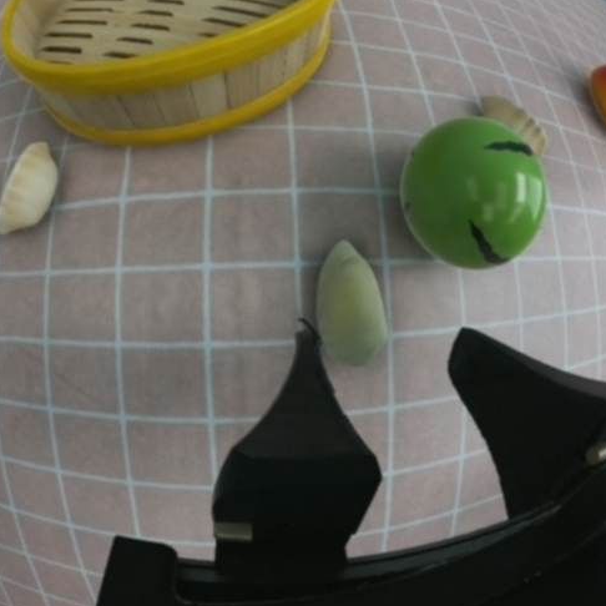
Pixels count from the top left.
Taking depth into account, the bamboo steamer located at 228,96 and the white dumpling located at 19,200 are thirteen centimetres apart.
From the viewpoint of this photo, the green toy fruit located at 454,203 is twelve centimetres away.
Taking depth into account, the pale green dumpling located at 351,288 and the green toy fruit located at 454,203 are six centimetres apart.
